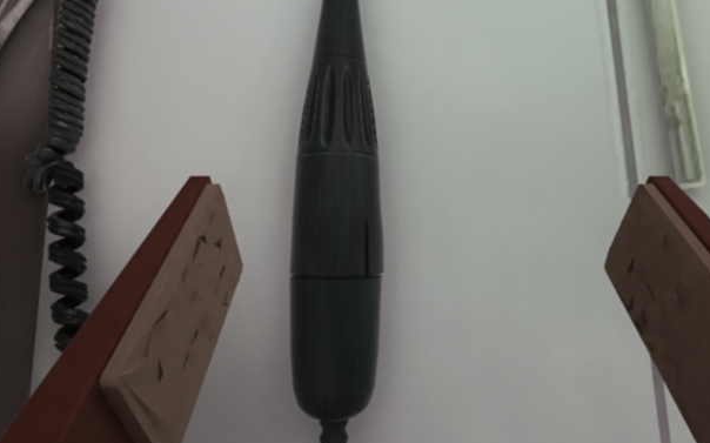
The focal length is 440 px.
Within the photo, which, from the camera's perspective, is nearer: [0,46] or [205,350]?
[205,350]

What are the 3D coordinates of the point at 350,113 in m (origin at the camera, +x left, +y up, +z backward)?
(0.001, 0.033, -0.134)

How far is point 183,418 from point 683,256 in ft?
0.26

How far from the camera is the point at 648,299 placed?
7.4cm

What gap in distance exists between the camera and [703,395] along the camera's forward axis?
0.200 feet

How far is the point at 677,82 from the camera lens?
142 mm

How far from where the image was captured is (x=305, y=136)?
0.446 ft

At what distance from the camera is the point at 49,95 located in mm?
157

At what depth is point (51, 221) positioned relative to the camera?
0.501 ft

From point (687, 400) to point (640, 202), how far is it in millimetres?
32

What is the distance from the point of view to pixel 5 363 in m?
0.16

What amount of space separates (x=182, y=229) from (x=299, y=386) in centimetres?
7.5

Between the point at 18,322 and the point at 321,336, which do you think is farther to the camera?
the point at 18,322

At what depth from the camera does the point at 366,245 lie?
13.0 cm

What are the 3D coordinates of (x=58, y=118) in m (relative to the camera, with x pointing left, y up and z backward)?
(0.099, 0.035, -0.154)

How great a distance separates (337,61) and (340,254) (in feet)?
0.20
